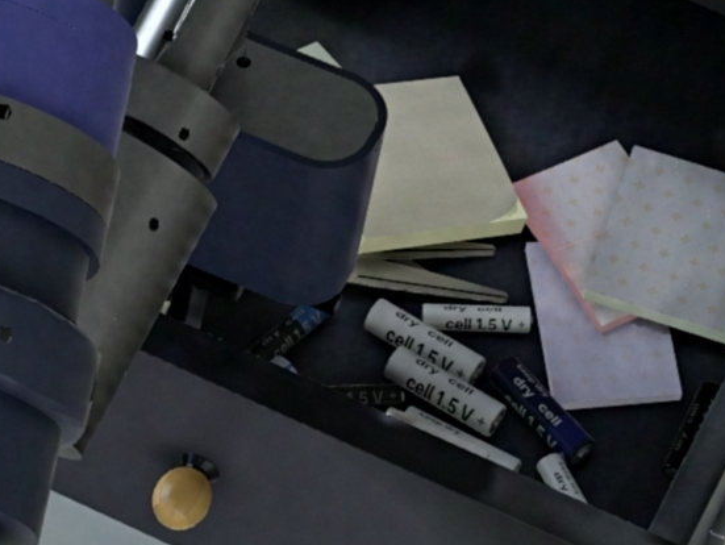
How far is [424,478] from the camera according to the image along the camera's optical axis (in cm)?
151.1

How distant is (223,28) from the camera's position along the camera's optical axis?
135.2 cm

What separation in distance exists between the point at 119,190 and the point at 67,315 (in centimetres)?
38.1

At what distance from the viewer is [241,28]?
1360 mm

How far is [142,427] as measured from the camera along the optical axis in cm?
157.9

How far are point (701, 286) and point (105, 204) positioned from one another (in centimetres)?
75.7

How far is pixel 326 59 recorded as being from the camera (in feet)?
5.696

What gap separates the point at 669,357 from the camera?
5.495ft

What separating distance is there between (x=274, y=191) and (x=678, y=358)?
10.13 inches

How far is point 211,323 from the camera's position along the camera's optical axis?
167.8cm

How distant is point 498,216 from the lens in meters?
1.691

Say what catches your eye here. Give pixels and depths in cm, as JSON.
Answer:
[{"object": "lilac notepad", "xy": [633, 348], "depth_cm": 167.6}, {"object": "scissors", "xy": [388, 281], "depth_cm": 168.1}, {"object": "small white battery", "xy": [513, 316], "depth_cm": 167.5}, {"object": "dark blue battery", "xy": [542, 411], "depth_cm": 164.9}]

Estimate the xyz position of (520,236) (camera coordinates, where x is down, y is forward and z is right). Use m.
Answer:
(-0.015, 1.708, 0.065)

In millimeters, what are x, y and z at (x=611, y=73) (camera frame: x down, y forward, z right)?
(-84, 1753, 104)
